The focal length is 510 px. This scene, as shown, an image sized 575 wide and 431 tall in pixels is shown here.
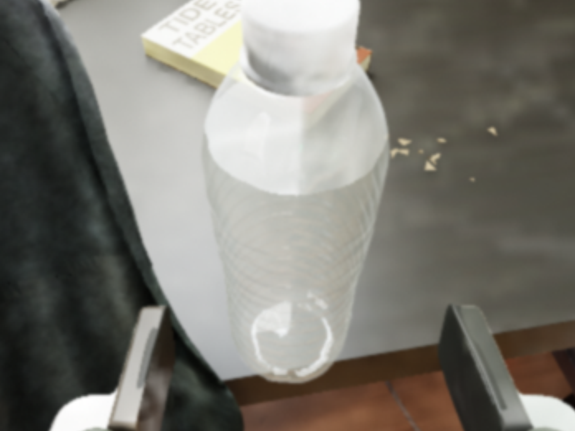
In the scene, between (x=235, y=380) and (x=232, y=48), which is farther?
(x=232, y=48)

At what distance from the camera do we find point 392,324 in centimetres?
28.9

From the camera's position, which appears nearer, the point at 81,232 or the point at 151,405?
the point at 151,405

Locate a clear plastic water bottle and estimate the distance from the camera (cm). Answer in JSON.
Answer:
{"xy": [329, 172], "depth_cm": 14.1}

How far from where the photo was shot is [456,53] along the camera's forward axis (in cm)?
44.5

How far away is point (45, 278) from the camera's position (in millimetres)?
193

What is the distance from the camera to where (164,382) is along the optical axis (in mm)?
132

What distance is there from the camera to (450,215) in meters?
0.337

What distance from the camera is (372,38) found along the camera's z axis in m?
0.457

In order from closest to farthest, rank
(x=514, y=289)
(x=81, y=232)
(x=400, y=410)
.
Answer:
(x=81, y=232) < (x=514, y=289) < (x=400, y=410)

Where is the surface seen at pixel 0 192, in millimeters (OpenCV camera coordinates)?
(-98, -8, 172)

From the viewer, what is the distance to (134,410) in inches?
4.21

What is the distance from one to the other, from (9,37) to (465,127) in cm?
31.8

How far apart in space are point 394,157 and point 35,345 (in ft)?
0.856

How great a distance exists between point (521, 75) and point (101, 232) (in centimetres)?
37.2

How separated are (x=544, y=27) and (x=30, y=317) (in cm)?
47.8

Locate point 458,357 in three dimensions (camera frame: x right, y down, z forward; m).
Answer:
(0.044, 0.036, 0.130)

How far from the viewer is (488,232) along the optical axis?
32.9 cm
